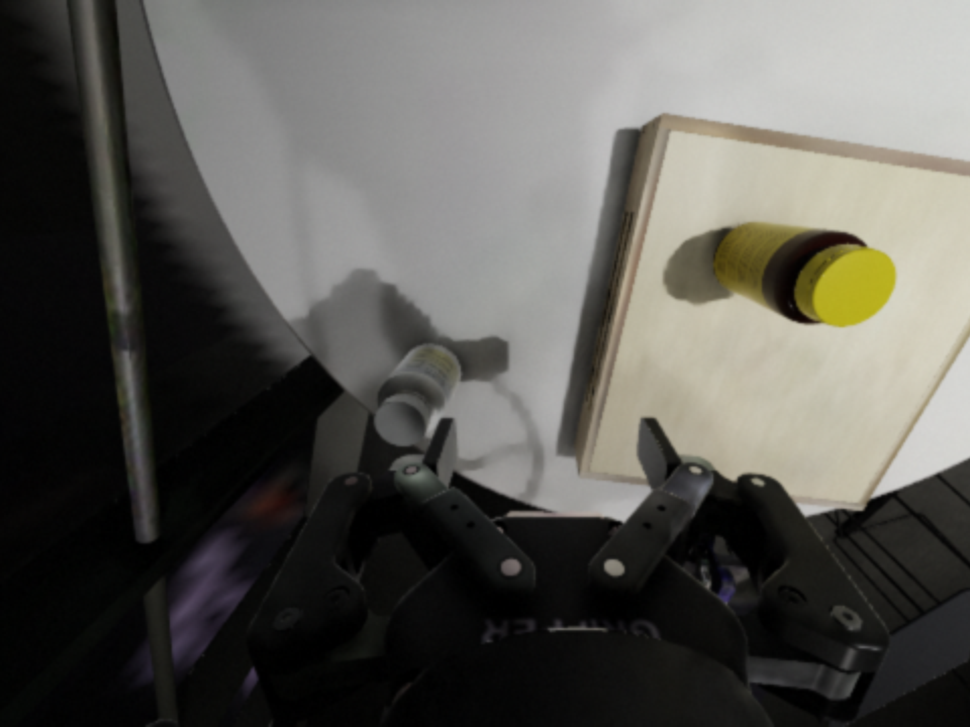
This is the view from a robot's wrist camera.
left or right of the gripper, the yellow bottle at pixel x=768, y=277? right
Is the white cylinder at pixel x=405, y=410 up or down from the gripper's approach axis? down
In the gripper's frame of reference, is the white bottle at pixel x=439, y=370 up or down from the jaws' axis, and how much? down: 3.2 cm
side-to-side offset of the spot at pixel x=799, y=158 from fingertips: right: 17.5 cm
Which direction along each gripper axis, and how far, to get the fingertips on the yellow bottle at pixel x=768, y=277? right: 12.6 cm, up: 6.3 cm, forward: 5.0 cm
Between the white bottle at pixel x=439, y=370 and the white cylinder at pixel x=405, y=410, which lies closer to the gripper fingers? the white cylinder
